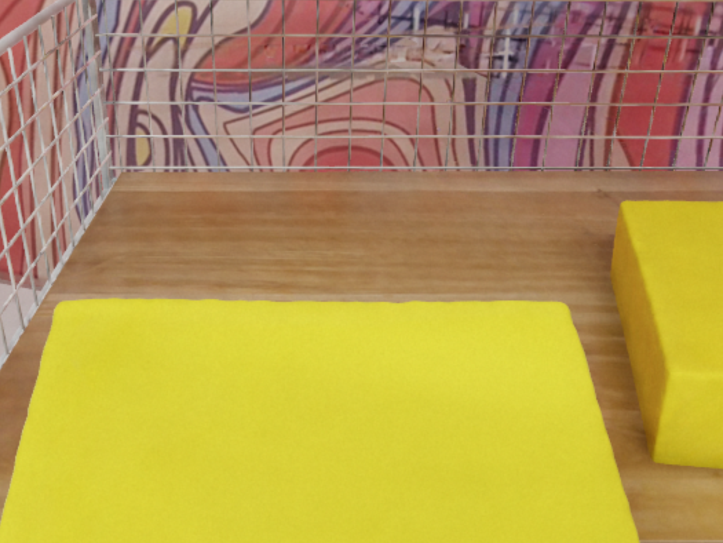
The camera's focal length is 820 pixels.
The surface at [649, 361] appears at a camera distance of 7 inches.
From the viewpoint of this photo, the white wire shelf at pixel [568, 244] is 11 inches away.
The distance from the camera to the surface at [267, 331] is 4 inches.
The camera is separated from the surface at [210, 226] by 11 inches.
